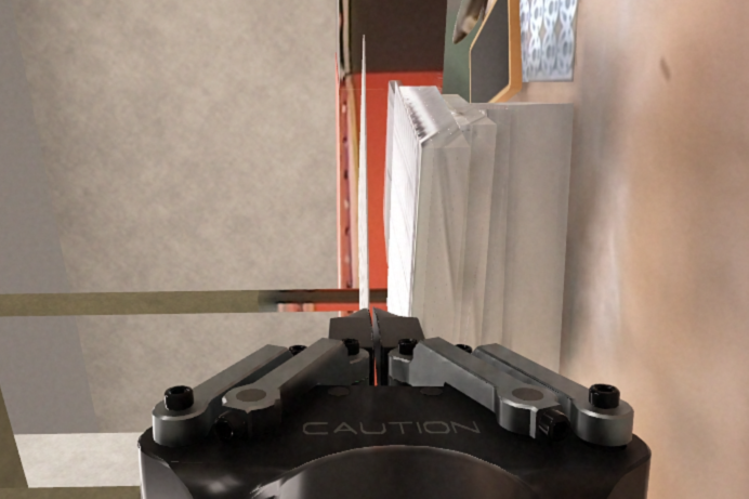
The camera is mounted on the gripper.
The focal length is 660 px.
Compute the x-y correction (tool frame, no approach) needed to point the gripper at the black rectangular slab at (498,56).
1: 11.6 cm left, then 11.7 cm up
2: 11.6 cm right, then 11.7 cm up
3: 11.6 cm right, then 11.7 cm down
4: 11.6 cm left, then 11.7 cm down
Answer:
2
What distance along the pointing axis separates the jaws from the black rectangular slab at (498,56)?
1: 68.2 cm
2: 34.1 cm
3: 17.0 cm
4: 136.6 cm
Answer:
2
